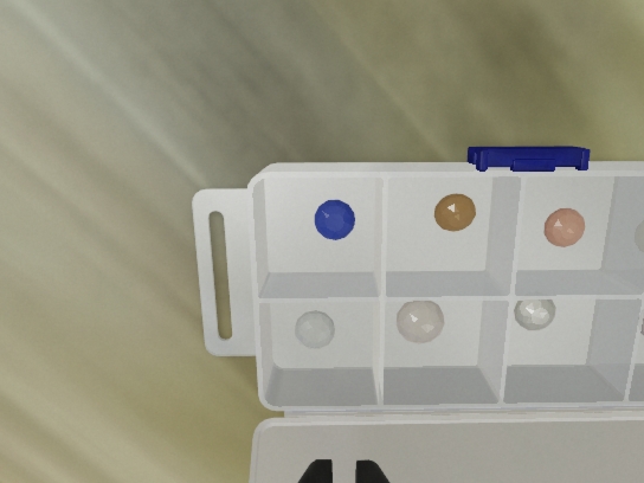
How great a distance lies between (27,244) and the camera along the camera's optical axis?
14.1 centimetres

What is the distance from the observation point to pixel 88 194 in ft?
0.450

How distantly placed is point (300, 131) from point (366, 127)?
0.018 m

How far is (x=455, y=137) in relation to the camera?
131mm

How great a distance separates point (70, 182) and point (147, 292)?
1.45 inches

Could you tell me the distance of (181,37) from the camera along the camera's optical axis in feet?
0.414

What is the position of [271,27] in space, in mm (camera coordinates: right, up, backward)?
(-13, 55, -125)

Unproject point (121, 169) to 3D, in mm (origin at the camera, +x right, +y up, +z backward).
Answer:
(-55, 20, -135)

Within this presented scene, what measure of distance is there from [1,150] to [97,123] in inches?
1.09

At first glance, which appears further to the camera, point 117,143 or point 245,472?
point 245,472

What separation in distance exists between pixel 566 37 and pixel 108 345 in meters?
0.156

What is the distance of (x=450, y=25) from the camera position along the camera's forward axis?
12.4 cm

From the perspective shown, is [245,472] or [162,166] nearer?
[162,166]

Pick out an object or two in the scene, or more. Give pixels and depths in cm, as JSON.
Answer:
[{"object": "clear gemstone", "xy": [308, 335], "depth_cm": 13.7}, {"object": "blue gemstone", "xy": [336, 219], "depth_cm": 12.9}, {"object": "brown gemstone", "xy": [452, 213], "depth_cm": 12.7}, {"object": "salmon-pink gemstone", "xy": [562, 232], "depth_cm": 12.8}]

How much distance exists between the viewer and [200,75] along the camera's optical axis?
12.8cm

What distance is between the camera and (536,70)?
0.126 metres

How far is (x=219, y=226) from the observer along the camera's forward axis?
13.9 centimetres
